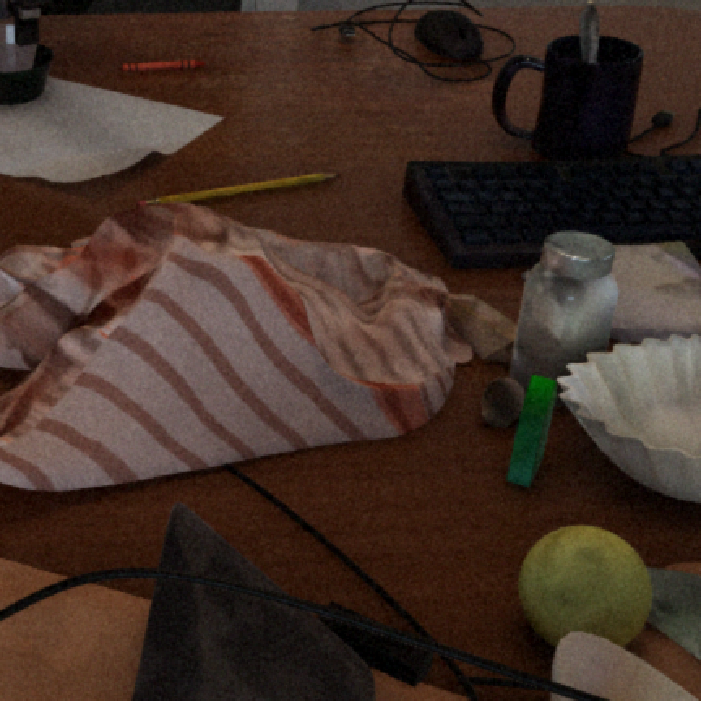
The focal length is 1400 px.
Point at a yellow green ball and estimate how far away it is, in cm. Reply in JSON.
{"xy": [606, 593], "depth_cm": 67.6}
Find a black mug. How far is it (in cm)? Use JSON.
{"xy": [588, 106], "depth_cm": 119.7}
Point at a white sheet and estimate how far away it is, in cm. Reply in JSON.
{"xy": [91, 119], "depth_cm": 130.3}
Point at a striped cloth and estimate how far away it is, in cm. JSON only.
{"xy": [268, 348], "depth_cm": 85.7}
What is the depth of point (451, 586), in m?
0.753
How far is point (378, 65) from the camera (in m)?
1.446
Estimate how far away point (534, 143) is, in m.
1.255
